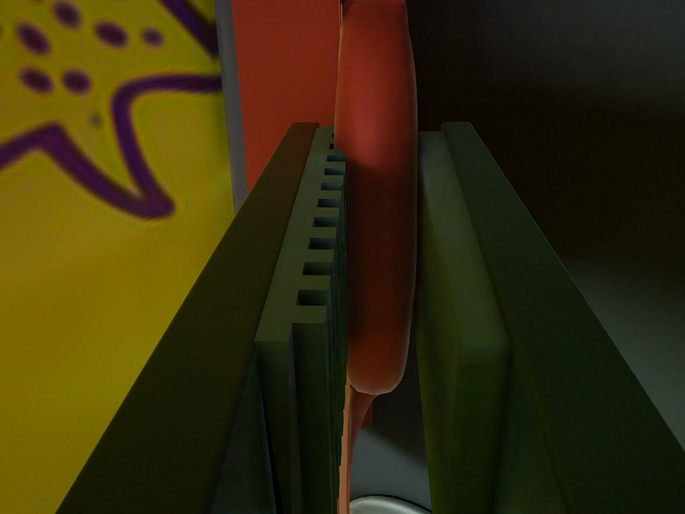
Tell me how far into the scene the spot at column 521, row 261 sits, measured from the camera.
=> 4.6 centimetres.
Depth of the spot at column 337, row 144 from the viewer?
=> 7.0 centimetres.
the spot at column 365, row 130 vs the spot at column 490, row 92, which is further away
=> The spot at column 490, row 92.
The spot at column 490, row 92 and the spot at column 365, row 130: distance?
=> 8.3 centimetres.
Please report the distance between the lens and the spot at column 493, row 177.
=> 6.1 centimetres.
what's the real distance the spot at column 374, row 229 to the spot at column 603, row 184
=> 7.9 centimetres.
